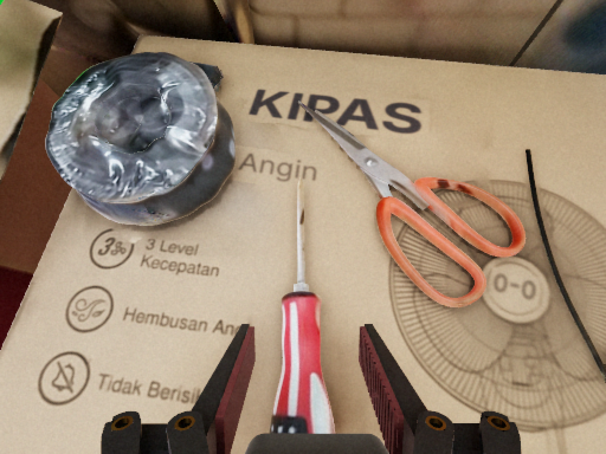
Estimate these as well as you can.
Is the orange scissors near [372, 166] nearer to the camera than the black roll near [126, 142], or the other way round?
black roll
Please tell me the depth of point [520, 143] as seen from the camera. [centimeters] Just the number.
29.7
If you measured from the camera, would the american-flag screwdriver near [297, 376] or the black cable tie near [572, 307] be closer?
american-flag screwdriver
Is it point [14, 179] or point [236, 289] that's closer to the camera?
point [236, 289]
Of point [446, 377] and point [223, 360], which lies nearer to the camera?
point [223, 360]
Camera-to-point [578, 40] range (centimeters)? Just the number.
33.0
